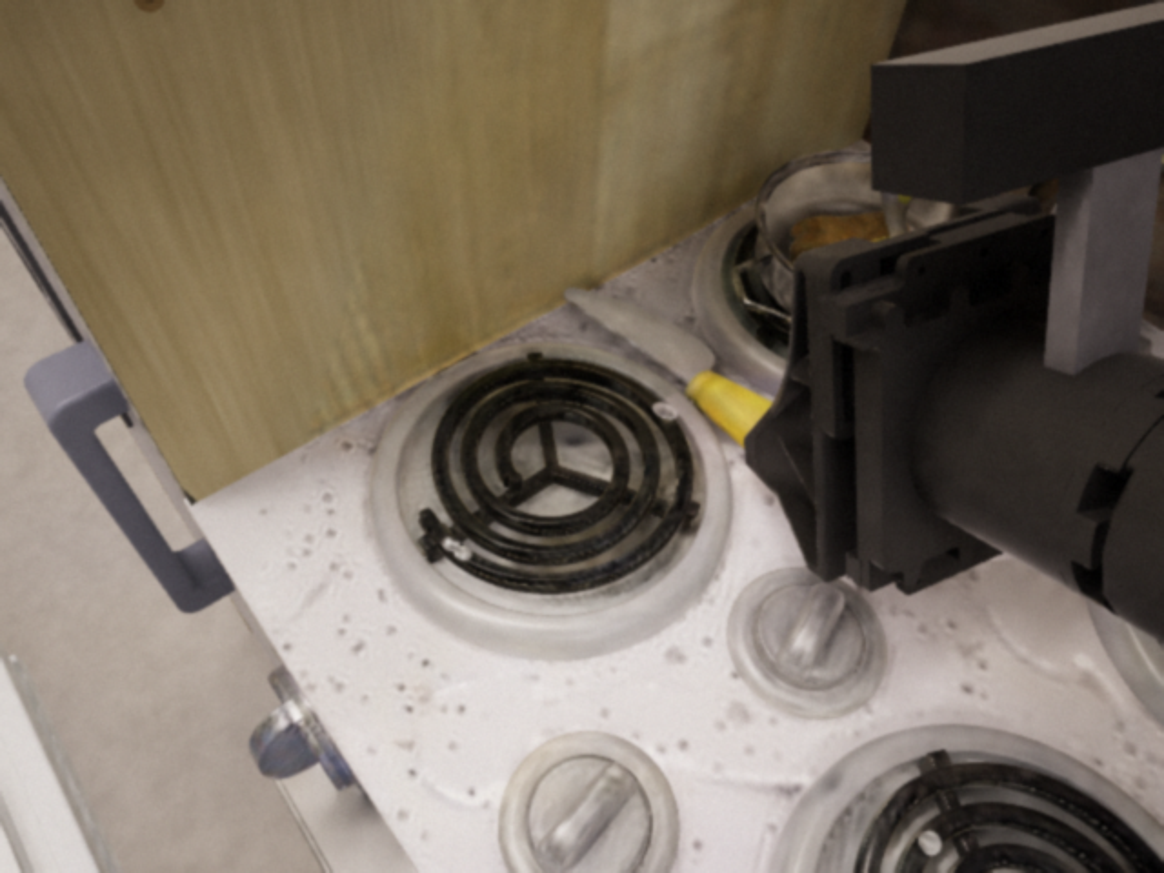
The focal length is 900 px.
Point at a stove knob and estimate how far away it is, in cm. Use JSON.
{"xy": [826, 655], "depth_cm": 29.3}
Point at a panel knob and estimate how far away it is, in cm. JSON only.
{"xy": [286, 755], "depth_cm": 33.8}
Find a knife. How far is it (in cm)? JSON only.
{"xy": [657, 337], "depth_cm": 37.9}
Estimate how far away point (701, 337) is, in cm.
39.3
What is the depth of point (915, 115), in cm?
17.4
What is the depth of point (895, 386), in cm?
22.3
